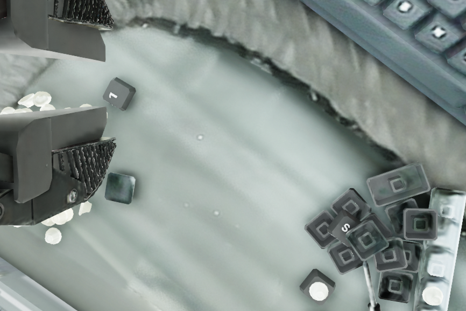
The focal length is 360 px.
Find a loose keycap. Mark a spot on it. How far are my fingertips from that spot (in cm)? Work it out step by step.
Where the fingertips would meet: at (98, 84), depth ~ 19.7 cm
Loose keycap: at (415, 177), depth ~ 20.5 cm
Forward = object depth - fingertip depth = 20.5 - 19.7 = 0.8 cm
Right of the fingertips ~ 17.8 cm
Down from the fingertips ~ 5.2 cm
Distance = sqrt(forward**2 + right**2 + down**2) = sqrt(0.8**2 + 17.8**2 + 5.2**2) = 18.6 cm
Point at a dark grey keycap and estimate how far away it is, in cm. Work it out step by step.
Pixel: (122, 96)
Edges: (107, 87), (130, 100)
Apparent span = sqrt((130 - 107)**2 + (100 - 87)**2) = 26 px
True span ~ 1.6 cm
Depth = focal length * true span / apparent span = 360 * 1.6 / 26 = 22.2 cm
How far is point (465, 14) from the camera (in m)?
0.16
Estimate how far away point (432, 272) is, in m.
0.20
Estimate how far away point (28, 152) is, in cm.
11.9
